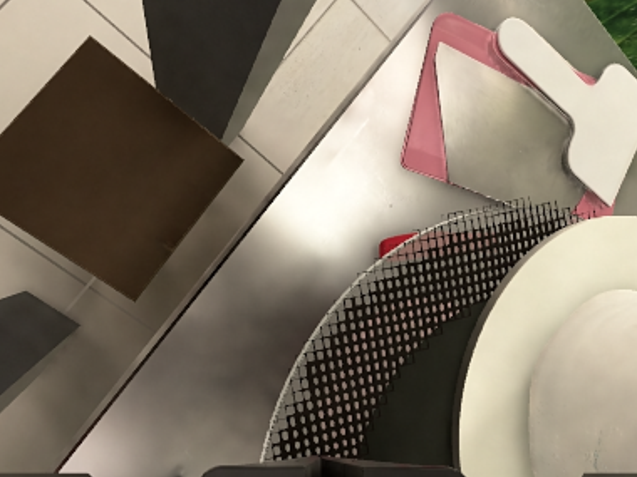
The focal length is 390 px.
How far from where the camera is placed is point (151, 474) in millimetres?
234

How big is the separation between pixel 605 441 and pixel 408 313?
3.54 inches

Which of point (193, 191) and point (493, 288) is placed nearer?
point (493, 288)

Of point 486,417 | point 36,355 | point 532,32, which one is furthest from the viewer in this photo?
point 36,355

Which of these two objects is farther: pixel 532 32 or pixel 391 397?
pixel 532 32

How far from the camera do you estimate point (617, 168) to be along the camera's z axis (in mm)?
356

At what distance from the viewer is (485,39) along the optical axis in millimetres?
318

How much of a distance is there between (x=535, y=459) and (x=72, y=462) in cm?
25.2

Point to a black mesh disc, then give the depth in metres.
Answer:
[423, 395], 0.186 metres

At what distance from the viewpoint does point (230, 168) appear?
57.7 centimetres

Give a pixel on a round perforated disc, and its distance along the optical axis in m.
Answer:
[337,305], 0.175 m

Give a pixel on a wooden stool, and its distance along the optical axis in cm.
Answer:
(113, 164), 52.2 cm

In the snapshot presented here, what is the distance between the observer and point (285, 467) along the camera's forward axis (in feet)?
0.332

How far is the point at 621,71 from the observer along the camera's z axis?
0.364 metres

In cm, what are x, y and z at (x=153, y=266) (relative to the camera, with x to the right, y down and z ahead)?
(-23.5, 4.2, 53.8)

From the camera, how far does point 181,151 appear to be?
55.3 centimetres

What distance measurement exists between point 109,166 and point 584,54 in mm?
541

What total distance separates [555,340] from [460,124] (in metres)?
0.173

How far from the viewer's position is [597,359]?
0.602 feet

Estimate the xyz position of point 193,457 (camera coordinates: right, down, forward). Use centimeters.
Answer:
(-8.1, 14.1, 24.3)
